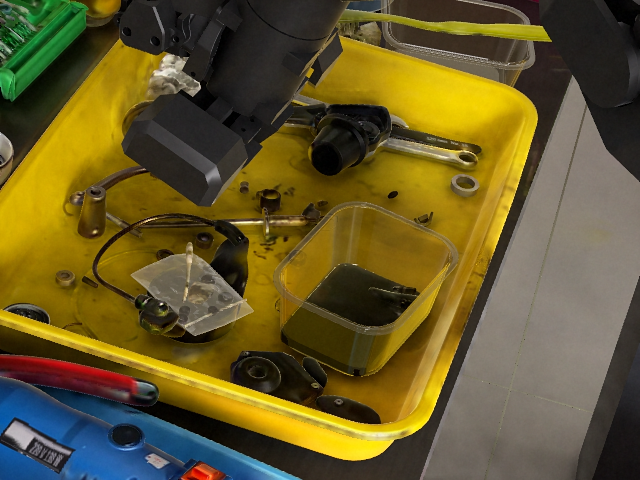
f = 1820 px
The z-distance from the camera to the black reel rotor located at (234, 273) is 1.058 m.
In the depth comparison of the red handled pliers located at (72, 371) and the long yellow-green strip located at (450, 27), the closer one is the red handled pliers.
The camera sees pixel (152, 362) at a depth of 0.966 m.
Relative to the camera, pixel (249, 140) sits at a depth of 1.050 m.
